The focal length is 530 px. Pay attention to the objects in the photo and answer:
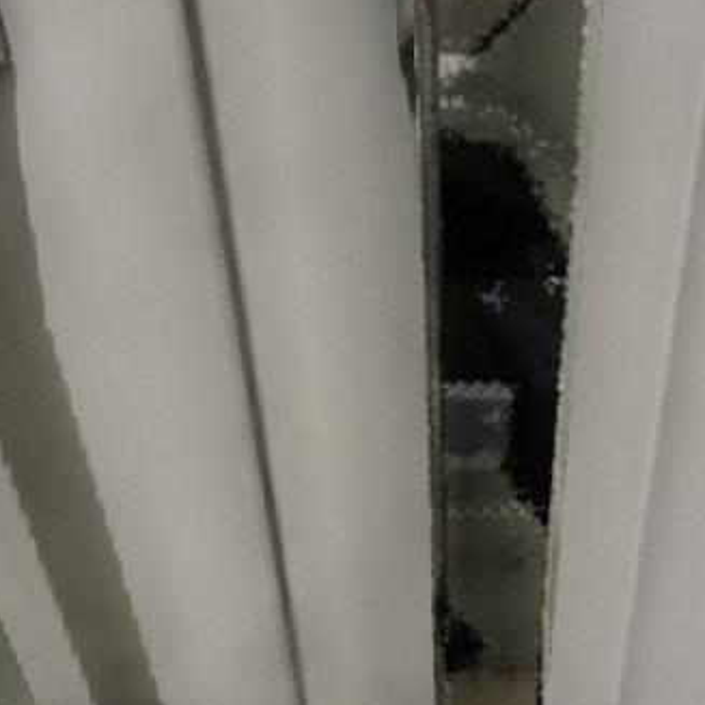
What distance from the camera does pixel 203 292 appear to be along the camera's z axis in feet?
0.239

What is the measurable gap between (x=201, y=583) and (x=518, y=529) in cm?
6.4

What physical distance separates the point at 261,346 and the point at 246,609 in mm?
47

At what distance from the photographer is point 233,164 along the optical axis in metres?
0.067

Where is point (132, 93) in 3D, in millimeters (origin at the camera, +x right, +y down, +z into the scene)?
(-24, -29, 67)

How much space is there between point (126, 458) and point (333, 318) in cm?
3.8

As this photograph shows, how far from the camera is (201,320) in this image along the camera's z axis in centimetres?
7.4

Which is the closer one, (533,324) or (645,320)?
(533,324)

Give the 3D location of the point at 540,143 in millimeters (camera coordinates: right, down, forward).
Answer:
(12, -13, 33)

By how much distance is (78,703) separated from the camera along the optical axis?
0.334 feet

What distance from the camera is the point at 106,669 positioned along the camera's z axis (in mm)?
98

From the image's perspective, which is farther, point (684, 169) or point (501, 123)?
point (684, 169)

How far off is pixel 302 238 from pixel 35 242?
3.4 cm

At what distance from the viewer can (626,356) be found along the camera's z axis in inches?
2.60

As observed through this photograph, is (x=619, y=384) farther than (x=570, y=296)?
Yes

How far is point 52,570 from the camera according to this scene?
92mm

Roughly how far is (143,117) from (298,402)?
0.039 meters

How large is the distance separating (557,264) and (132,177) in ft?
0.179

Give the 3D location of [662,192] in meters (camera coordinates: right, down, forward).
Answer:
(0.037, -0.019, 0.060)

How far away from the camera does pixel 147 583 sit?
0.090 meters

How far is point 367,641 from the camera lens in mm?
88
